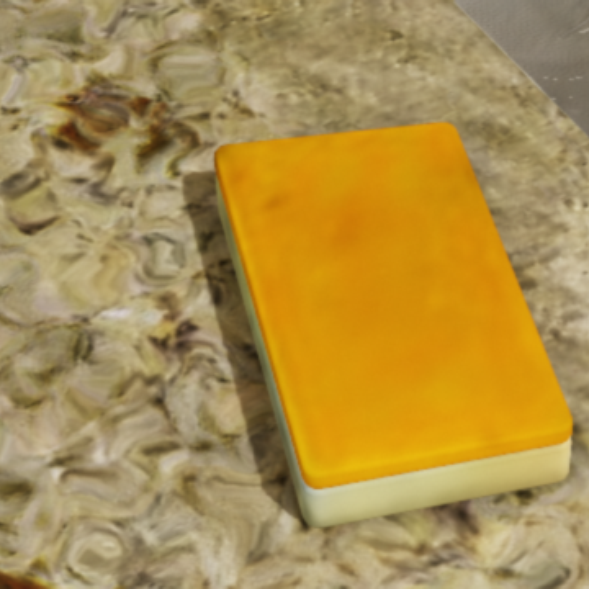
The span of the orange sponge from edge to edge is 71 mm.
